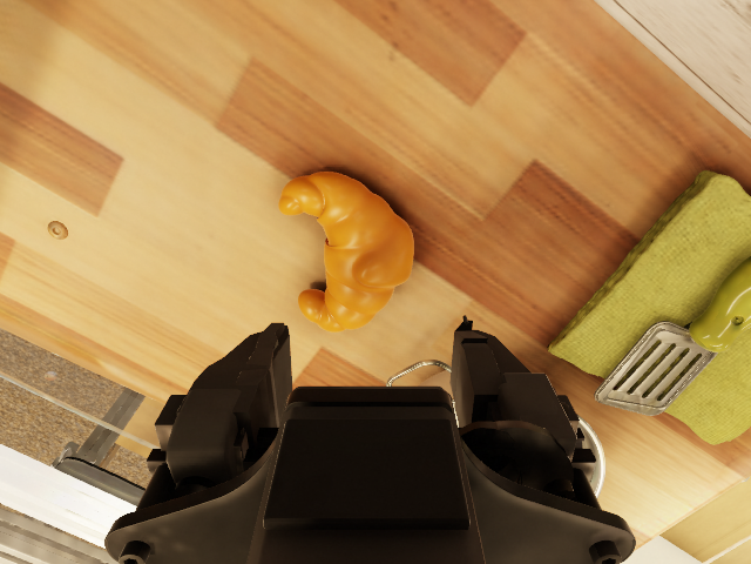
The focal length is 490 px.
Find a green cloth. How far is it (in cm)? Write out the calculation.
Position in the image: (675, 262)
Edges: (587, 372), (745, 191)
Apparent size = √((745 − 587)² + (372 − 191)²) = 240 px
Physical size ≈ 8.9 cm
Distance = focal length × physical size / apparent size = 490 × 8.9 / 240 = 18.2 cm
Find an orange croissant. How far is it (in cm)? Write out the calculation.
Position in the image: (357, 236)
Edges: (335, 172), (366, 324)
Apparent size = √((366 − 335)² + (324 − 172)²) = 155 px
Physical size ≈ 6.1 cm
Distance = focal length × physical size / apparent size = 490 × 6.1 / 155 = 19.3 cm
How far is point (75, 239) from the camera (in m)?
0.205
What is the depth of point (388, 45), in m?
0.167
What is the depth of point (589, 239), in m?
0.196
